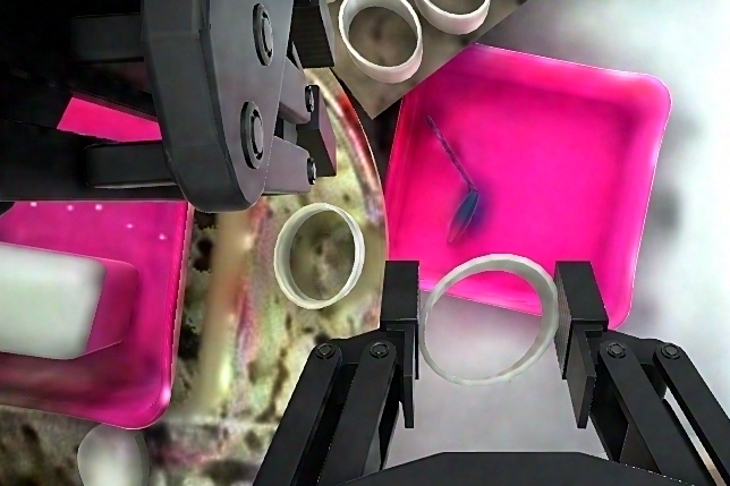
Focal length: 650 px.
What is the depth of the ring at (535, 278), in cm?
14.3
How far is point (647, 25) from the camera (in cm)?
29.0
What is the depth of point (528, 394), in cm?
27.4
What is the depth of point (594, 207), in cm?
28.0
